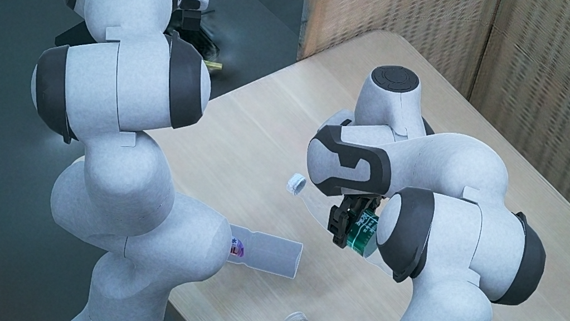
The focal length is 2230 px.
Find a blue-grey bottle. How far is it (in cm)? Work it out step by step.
Pixel: (266, 260)
Endpoints: (257, 269), (266, 234)
Size in the image = √((266 - 257)² + (269 - 234)²) = 36 px
Actual size ≈ 5.6 cm
Distance = focal length × actual size / size in the image = 2230 × 5.6 / 36 = 346.9 cm
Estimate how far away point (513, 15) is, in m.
4.154
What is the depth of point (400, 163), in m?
2.934
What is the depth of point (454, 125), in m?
3.779
